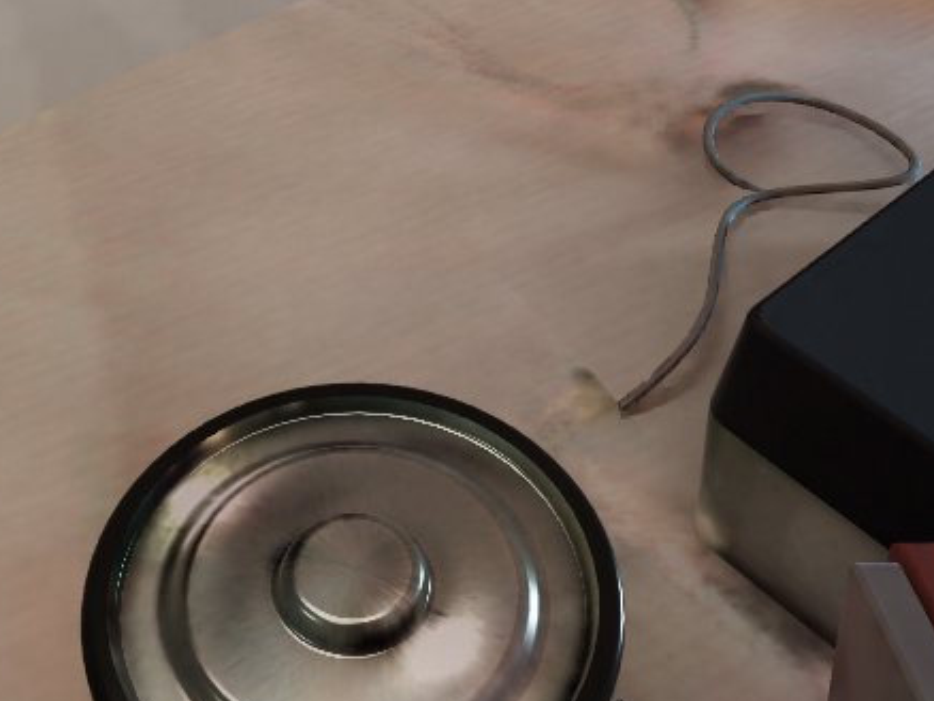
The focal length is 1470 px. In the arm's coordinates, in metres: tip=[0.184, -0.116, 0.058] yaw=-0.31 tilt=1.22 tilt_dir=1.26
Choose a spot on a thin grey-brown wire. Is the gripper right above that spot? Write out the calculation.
Thin grey-brown wire: at (907, 177)
Going straight down, the gripper lands: below the picture
Offset right in the picture ≈ 0.072 m
Offset up in the picture ≈ 0.090 m
Picture right, in the arm's axes = (cos(yaw), sin(yaw)) = (cos(-0.31), sin(-0.31)) = (0.952, -0.305)
Picture up, in the arm's axes = (-sin(yaw), cos(yaw)) = (0.305, 0.952)
Move = offset right × picture right + offset up × picture up = 0.072 × (0.952, -0.305) + 0.090 × (0.305, 0.952) = (0.096, 0.064) m
New position = tip + move = (0.184, -0.116) + (0.096, 0.064) = (0.280, -0.052) m
Distance to move = √(0.096² + 0.064²) = 0.115 m
Lined up (within 0.02 m)? 0.115 ≥ 0.02, so no
